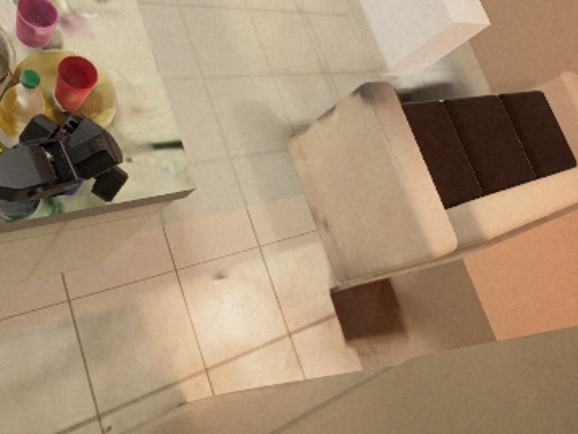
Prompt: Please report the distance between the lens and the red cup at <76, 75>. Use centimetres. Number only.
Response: 106.0

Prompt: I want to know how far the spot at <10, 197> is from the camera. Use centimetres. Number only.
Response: 63.9

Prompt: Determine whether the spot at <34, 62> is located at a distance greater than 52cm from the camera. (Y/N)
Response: Y

